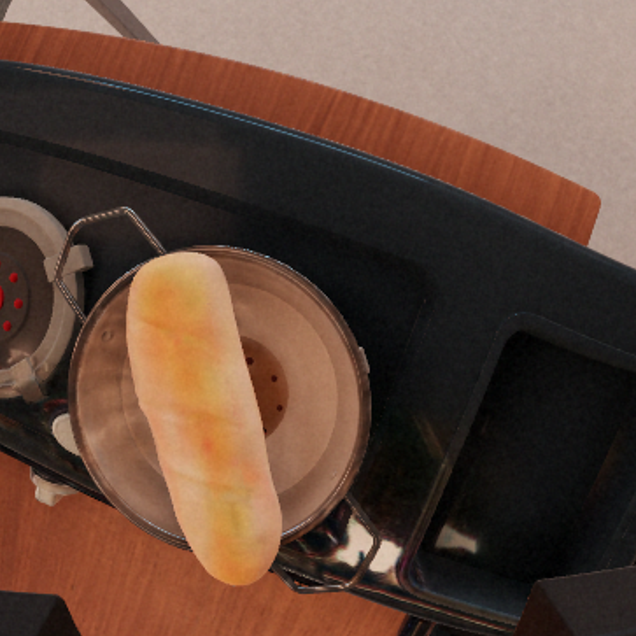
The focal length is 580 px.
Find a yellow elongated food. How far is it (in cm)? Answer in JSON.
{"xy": [246, 528], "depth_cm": 15.7}
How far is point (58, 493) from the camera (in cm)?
23.3
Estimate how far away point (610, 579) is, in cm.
4.9
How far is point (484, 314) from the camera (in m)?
0.191
